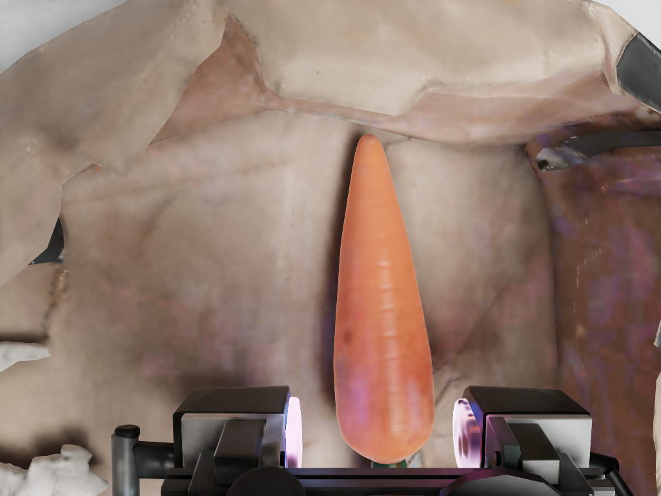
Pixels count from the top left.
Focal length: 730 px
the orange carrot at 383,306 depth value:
205 mm.
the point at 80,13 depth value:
199 mm.
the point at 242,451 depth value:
157 mm.
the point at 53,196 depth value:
127 mm.
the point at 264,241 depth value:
219 mm.
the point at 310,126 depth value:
216 mm.
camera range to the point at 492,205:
234 mm.
